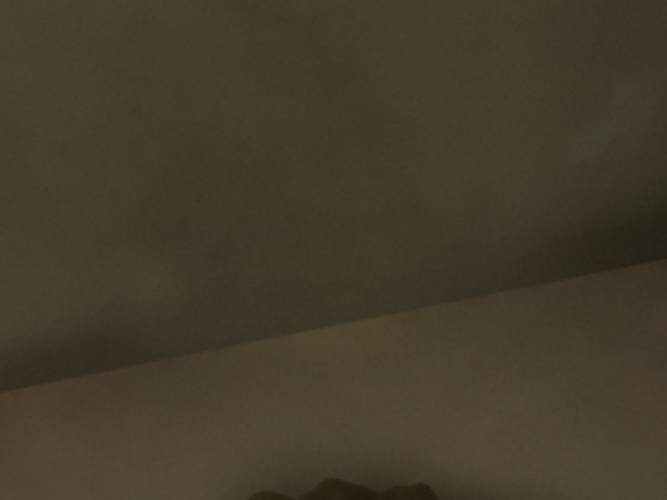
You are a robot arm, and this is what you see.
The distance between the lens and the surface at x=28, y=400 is 6.1 in.
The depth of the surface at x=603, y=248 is 6.3 in.
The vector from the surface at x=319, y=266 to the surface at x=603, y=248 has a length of 2.1 in.
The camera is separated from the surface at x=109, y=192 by 5.3 in.
